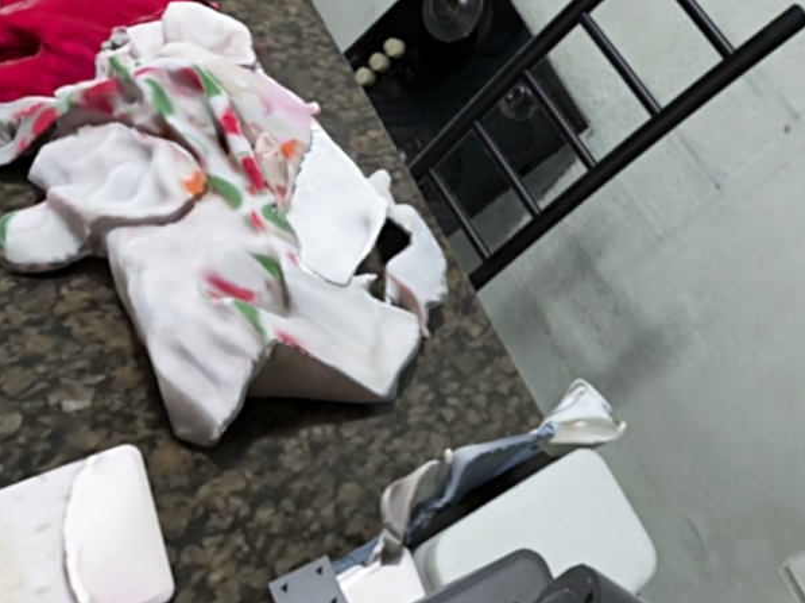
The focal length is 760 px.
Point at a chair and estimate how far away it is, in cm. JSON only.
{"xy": [785, 31], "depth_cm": 73.2}
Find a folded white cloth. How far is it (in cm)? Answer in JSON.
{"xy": [100, 548], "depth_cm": 42.3}
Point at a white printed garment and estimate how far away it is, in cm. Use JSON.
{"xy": [208, 351], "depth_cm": 47.9}
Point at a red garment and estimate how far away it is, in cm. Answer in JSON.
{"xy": [50, 23], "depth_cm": 57.1}
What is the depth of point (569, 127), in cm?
86.1
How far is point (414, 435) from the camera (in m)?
0.625
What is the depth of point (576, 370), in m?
1.426
